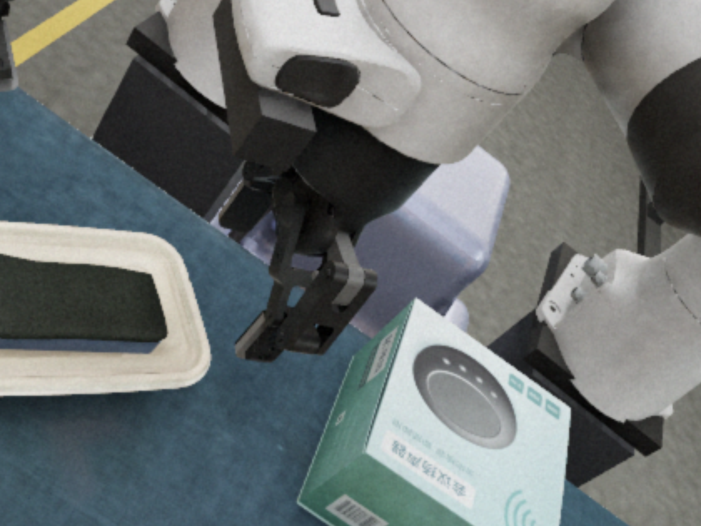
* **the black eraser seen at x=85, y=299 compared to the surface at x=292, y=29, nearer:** The surface at x=292, y=29.
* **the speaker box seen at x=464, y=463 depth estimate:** 60cm.
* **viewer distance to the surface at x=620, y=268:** 89cm.
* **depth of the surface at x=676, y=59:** 32cm.
